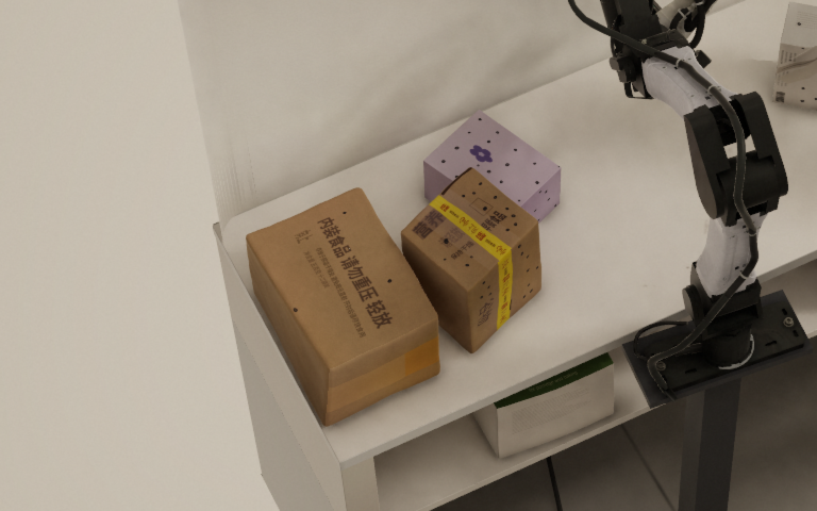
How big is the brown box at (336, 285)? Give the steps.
True size ≈ 25.9 cm
Opposite edges: (299, 213), (392, 394)
Size in pixels = √((392 - 299)² + (394 - 213)²) = 203 px
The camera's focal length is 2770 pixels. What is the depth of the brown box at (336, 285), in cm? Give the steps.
Distance = focal length × true size / size in pixels = 2770 × 25.9 / 203 = 353.4 cm
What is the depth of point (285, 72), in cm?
350.1
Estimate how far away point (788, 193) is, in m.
3.670
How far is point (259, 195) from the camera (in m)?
3.685
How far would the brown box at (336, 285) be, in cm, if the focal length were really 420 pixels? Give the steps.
Distance = focal length × true size / size in pixels = 420 × 25.9 / 203 = 53.6 cm
